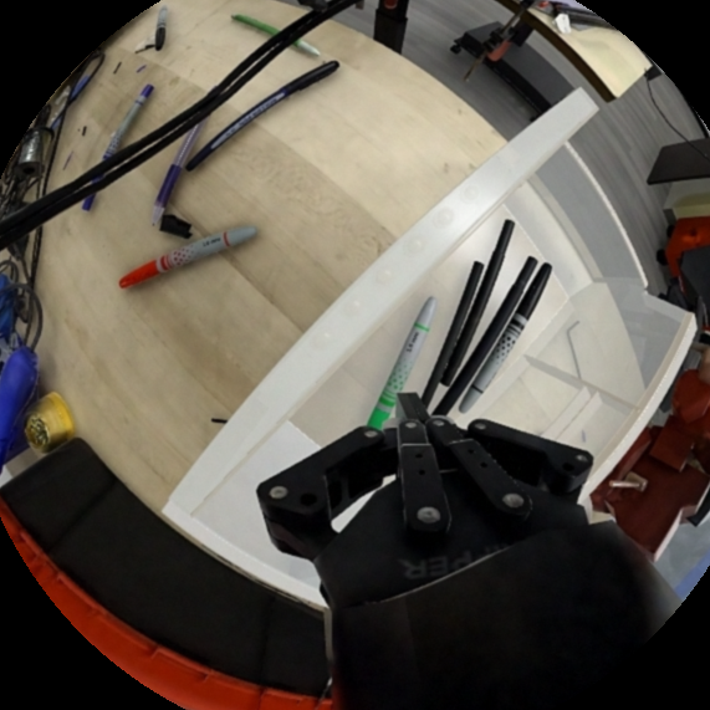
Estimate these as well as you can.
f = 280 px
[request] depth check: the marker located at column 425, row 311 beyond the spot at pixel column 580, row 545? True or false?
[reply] true
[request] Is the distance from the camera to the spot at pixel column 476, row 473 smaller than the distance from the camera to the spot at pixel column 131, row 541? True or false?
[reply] true
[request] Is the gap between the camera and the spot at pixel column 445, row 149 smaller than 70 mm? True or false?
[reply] false
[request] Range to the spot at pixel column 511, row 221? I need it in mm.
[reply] about 164 mm
